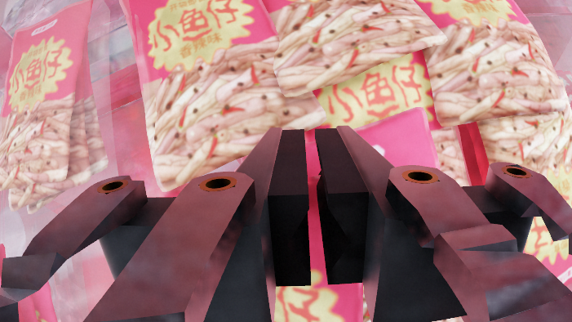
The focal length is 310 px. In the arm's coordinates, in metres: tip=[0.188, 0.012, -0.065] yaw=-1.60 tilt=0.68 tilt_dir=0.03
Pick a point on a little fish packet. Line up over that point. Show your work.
Little fish packet: at (501, 59)
Where the gripper would land: (311, 174)
Offset right in the image ≈ 0.093 m
Offset up in the image ≈ 0.048 m
Image right, in the arm's axes = (cos(yaw), sin(yaw)) = (cos(-1.60), sin(-1.60)) = (-0.029, -1.000)
Image up, in the arm's axes = (-sin(yaw), cos(yaw)) = (1.000, -0.029)
Move = offset right × image right + offset up × image up = 0.093 × (-0.029, -1.000) + 0.048 × (1.000, -0.029) = (0.045, -0.094) m
New position = tip + move = (0.188, 0.012) + (0.045, -0.094) = (0.233, -0.082) m
Distance to move = √(0.045² + (-0.094)²) = 0.104 m
Lined up before the move (within 0.02 m)? 0.104 ≥ 0.02, so no
